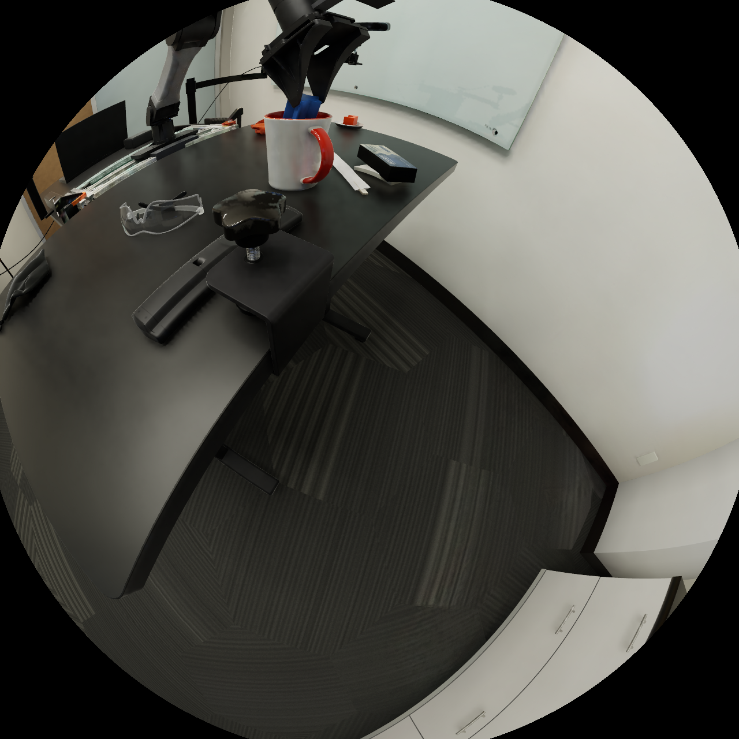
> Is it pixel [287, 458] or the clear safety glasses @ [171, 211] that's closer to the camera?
the clear safety glasses @ [171, 211]
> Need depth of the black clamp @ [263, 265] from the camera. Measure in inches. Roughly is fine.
7 inches
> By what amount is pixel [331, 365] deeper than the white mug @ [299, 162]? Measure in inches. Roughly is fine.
34 inches
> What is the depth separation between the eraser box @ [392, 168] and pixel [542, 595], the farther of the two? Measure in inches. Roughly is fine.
14 inches
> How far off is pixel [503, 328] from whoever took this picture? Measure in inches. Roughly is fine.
48 inches
